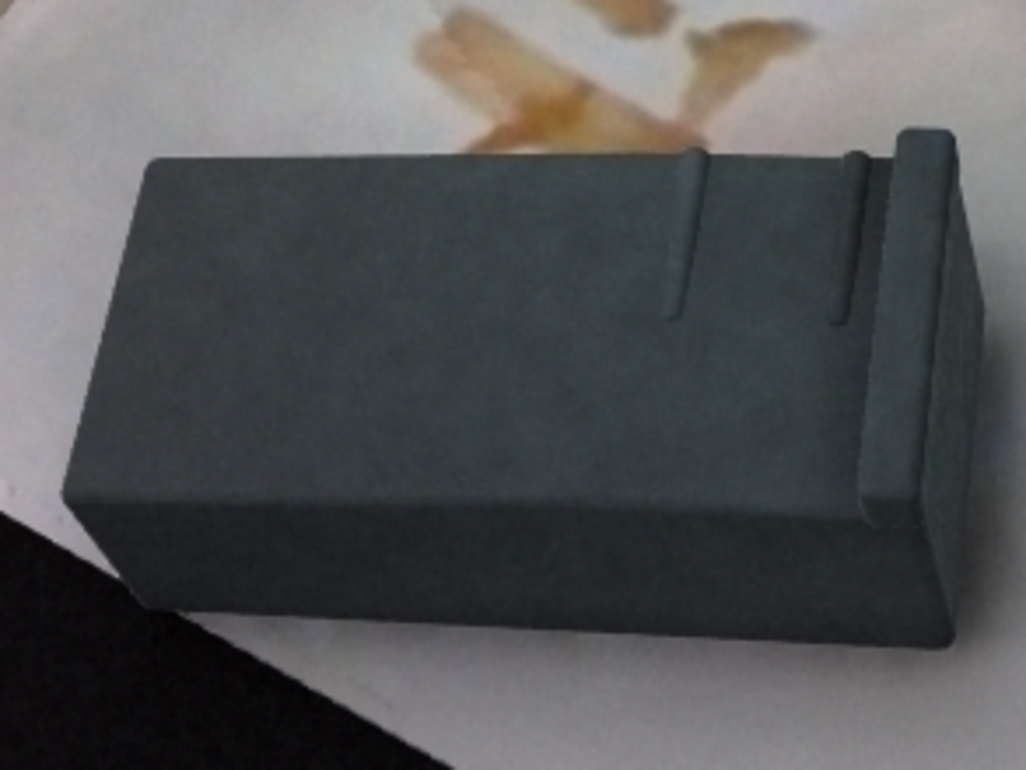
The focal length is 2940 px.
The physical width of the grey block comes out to 6.8 centimeters.
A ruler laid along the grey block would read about 12.3 centimeters.
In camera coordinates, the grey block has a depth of 39.1 centimeters.
